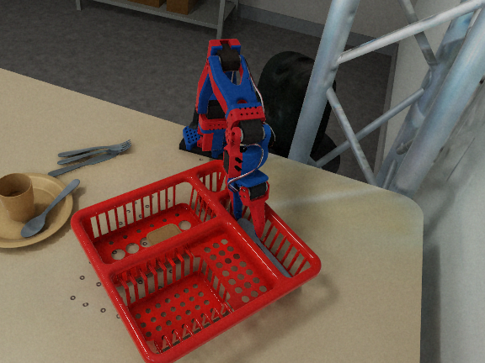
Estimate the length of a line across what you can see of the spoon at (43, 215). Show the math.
True size ≈ 13.7 cm
Edges: (23, 236), (79, 180)
Size in the image = √((79 - 23)² + (236 - 180)²) = 79 px
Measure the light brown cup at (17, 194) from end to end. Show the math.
True size ≈ 8.0 cm
Edges: (7, 174), (29, 218)
Size in the image = √((29 - 7)² + (218 - 174)²) = 49 px
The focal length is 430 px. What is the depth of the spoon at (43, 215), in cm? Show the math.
Depth = focal length × true size / size in the image = 430 × 13.7 / 79 = 74.6 cm
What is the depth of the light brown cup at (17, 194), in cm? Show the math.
Depth = focal length × true size / size in the image = 430 × 8.0 / 49 = 70.2 cm
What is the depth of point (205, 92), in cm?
74.5
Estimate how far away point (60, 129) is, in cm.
89.8
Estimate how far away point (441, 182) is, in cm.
103.5
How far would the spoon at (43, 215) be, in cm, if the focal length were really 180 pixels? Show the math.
Depth = focal length × true size / size in the image = 180 × 13.7 / 79 = 31.2 cm
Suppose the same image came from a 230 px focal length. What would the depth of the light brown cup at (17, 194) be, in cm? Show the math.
Depth = focal length × true size / size in the image = 230 × 8.0 / 49 = 37.6 cm
